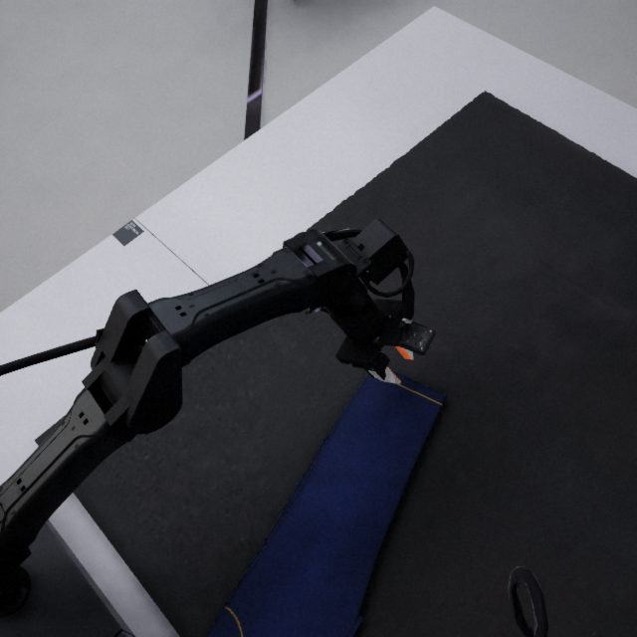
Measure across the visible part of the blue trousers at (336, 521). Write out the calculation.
True size: about 13.8 cm
Edge pixels: (290, 494), (380, 548)
Size in pixels = sqrt((380 - 290)^2 + (548 - 494)^2) = 105 px
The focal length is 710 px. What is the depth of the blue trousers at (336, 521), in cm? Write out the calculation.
Distance = focal length * true size / size in pixels = 710 * 13.8 / 105 = 93.3 cm
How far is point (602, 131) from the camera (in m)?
1.28
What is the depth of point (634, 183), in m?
1.19
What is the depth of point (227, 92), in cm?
253.1
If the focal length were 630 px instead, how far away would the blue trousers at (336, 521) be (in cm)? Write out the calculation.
Distance = focal length * true size / size in pixels = 630 * 13.8 / 105 = 82.8 cm
